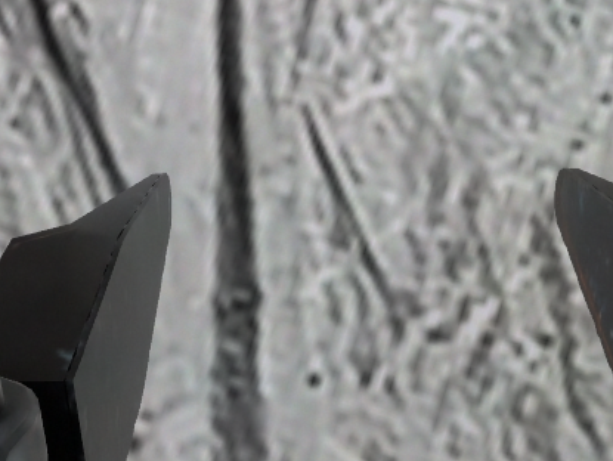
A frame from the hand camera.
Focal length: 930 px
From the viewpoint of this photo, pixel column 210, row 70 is 20.6 centimeters away.
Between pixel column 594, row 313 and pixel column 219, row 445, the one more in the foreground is pixel column 594, row 313.
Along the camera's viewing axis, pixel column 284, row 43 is 20.7 centimeters out.
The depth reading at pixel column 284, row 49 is 20.7 centimeters.
